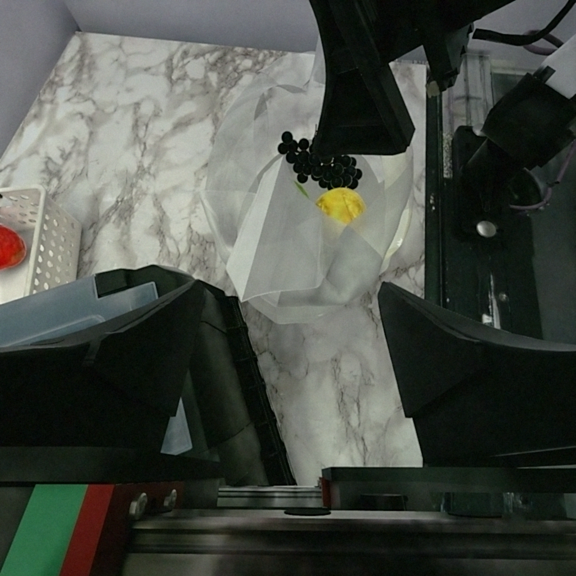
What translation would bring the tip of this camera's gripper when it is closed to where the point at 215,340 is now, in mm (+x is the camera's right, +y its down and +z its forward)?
(-54, 45, 71)

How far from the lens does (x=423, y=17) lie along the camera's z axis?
146mm

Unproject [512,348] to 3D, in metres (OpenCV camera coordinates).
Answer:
(0.049, 0.013, 0.063)

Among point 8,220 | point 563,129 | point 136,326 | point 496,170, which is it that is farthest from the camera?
point 8,220

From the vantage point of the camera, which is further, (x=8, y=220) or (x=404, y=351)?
(x=8, y=220)

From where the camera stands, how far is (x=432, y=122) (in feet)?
1.696

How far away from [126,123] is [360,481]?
63.0 centimetres

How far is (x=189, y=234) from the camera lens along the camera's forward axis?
43.5 cm

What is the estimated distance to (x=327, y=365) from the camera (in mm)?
372

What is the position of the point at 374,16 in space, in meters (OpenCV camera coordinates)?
(0.041, -0.127, 0.134)

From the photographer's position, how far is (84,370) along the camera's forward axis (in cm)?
7.6

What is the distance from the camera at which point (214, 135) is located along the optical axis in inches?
19.51

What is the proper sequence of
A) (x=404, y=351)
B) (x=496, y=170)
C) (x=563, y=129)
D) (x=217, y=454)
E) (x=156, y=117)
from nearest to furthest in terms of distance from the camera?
1. (x=404, y=351)
2. (x=217, y=454)
3. (x=563, y=129)
4. (x=496, y=170)
5. (x=156, y=117)

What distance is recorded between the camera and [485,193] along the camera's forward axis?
1.341ft

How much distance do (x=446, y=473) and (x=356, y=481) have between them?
22mm

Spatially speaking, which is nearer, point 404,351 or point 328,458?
point 404,351

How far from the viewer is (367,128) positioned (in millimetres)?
196

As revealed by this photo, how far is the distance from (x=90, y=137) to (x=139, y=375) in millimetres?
575

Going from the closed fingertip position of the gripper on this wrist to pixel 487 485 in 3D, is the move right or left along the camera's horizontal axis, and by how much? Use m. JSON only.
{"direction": "right", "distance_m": 0.048}

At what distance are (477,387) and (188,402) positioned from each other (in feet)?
0.486

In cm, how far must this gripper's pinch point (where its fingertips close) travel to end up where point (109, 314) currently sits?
12.0

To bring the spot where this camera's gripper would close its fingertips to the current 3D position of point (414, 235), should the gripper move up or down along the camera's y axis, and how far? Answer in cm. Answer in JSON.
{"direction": "up", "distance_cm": 7.3}

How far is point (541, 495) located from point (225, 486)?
0.414m

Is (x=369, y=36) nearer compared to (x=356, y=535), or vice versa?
(x=356, y=535)

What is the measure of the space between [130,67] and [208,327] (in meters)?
0.617

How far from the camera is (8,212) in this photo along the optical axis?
0.397 meters

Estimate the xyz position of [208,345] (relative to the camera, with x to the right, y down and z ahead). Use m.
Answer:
(-0.055, 0.040, 0.197)
